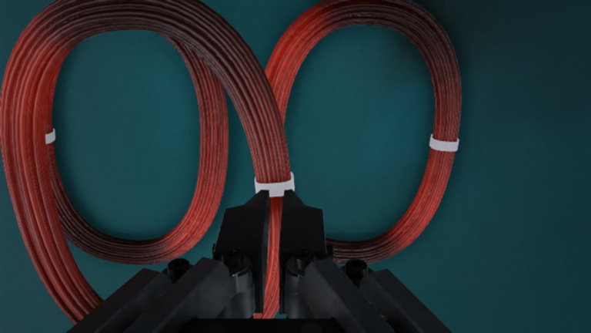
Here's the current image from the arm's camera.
How much distance separates the camera from pixel (255, 74)? In millimeters, please.
about 180 mm
How far back from the lens is the red wire coil near (443, 85)? In millimeters, please.
about 268 mm
Estimate the camera's range to pixel (21, 145). In millimeters, please.
about 189 mm
Answer this for the image: pixel (273, 99) closer to the camera than pixel (229, 253)? (yes/no)
no
Give me the range from the camera to pixel (298, 46). In millimeters, please.
about 261 mm
Need depth of pixel (247, 206) from the camera. In millimeters, please.
about 171 mm
How much distance separates the camera from pixel (71, 10)? In millimeters, please.
about 173 mm
